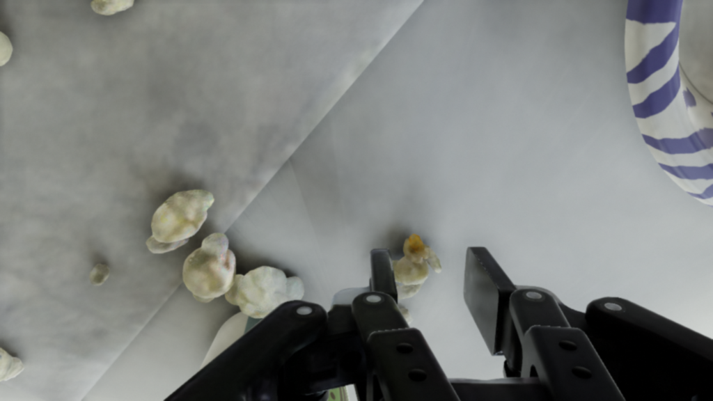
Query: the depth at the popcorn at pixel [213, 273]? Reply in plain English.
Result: Around 17.0 centimeters.
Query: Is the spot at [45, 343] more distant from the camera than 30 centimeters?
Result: No.
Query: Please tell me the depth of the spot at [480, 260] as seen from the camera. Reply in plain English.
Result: Estimated at 15.4 centimeters.
